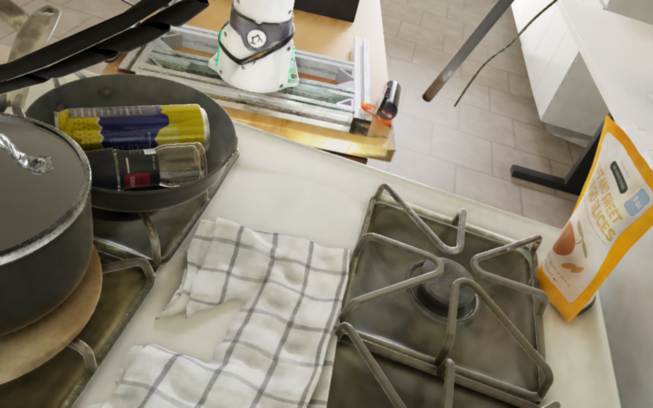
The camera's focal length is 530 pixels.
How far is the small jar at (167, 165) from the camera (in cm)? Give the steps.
Physical span ≈ 8.5 cm
Opposite edges: (116, 170), (206, 162)
Apparent span = √((206 − 116)² + (170 − 162)²) = 90 px
Depth = focal length × physical span ÷ apparent span = 530 × 8.5 ÷ 90 = 50.1 cm
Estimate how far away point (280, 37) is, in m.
0.999
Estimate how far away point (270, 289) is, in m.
0.512
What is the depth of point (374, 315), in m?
0.554
